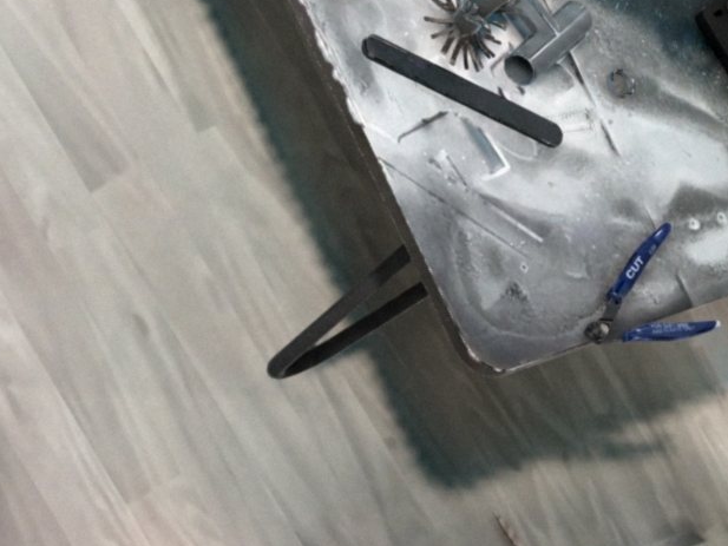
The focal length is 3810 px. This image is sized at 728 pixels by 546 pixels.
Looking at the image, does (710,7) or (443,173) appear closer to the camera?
(443,173)

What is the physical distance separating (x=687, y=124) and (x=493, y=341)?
31.0cm

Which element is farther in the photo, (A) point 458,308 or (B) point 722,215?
(B) point 722,215

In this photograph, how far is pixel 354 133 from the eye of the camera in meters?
2.74

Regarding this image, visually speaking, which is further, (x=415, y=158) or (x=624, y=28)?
(x=624, y=28)

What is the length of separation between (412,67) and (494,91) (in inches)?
3.09

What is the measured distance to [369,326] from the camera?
298.7 cm

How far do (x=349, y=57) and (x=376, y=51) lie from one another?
0.02 metres

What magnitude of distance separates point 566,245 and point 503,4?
7.26 inches

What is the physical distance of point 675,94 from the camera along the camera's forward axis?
9.639ft

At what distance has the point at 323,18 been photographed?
275.1cm

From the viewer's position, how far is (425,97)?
9.117 feet

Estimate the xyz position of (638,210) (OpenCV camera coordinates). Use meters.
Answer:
(0.207, -0.047, 2.862)

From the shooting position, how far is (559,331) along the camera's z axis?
2762mm

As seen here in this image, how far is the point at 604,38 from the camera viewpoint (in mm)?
2917

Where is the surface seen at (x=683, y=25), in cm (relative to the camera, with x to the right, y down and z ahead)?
(25.0, -19.4, 297.6)

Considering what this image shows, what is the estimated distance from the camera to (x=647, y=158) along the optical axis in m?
2.89
